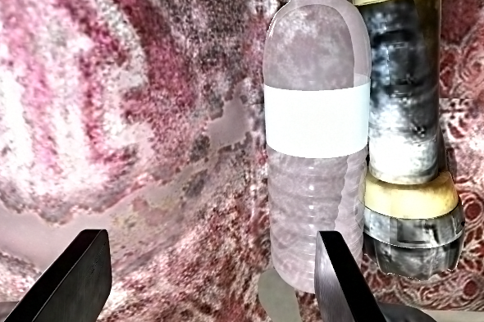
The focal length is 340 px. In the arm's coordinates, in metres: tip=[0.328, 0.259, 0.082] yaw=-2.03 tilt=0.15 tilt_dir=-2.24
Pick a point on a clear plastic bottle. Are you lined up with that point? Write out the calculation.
Clear plastic bottle: pixel (321, 68)
Going straight down, the gripper lands at: (203, 161)
Offset right in the image ≈ 0.059 m
Offset up in the image ≈ 0.050 m
Image right, in the arm's axes = (cos(yaw), sin(yaw)) = (cos(-2.03), sin(-2.03)) = (-0.443, -0.896)
Image up, in the arm's axes = (-sin(yaw), cos(yaw)) = (0.896, -0.443)
Move = offset right × image right + offset up × image up = 0.059 × (-0.443, -0.896) + 0.050 × (0.896, -0.443) = (0.019, -0.075) m
Target = tip + move = (0.328, 0.259) + (0.019, -0.075) = (0.347, 0.184) m
Distance to move = √(0.019² + (-0.075)²) = 0.077 m
Lined up (within 0.02 m)? 0.077 ≥ 0.02, so no
